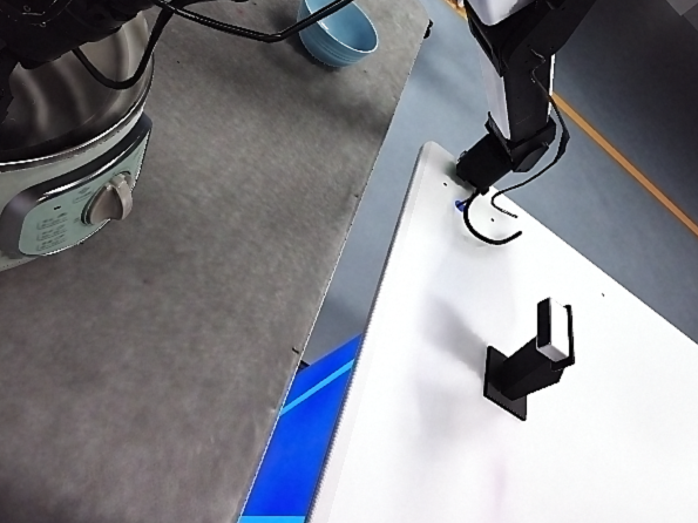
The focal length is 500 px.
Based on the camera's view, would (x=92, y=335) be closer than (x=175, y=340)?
Yes

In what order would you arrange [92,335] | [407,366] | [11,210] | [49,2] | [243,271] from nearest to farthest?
1. [49,2]
2. [11,210]
3. [92,335]
4. [243,271]
5. [407,366]

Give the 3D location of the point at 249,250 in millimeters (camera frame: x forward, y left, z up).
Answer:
(467, 93, 11)

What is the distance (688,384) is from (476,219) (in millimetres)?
451

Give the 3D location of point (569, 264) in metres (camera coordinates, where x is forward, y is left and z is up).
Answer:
(0.794, -0.346, -0.004)

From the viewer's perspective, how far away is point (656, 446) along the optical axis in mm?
680

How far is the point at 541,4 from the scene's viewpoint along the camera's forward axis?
35.9 cm

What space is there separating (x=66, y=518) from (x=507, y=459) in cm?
39.9

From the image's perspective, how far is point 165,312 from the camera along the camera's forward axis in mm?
393

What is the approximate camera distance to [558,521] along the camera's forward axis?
51.9 centimetres

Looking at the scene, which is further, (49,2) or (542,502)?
(542,502)

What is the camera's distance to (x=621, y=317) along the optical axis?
80.1 cm

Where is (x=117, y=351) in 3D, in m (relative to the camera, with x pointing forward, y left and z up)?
(0.359, 0.165, -0.064)

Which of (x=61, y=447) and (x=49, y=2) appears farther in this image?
(x=61, y=447)

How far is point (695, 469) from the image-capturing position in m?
0.703

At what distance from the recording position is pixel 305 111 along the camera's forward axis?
61.2 centimetres

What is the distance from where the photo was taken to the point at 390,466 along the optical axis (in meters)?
0.442

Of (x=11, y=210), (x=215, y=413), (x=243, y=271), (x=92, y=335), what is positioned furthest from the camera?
(x=243, y=271)

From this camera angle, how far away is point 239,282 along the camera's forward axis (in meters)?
0.445

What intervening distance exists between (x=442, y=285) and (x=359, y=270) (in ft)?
3.420

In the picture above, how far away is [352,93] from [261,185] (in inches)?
10.14

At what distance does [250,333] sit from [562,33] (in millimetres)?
350

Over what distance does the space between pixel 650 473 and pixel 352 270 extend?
3.509ft
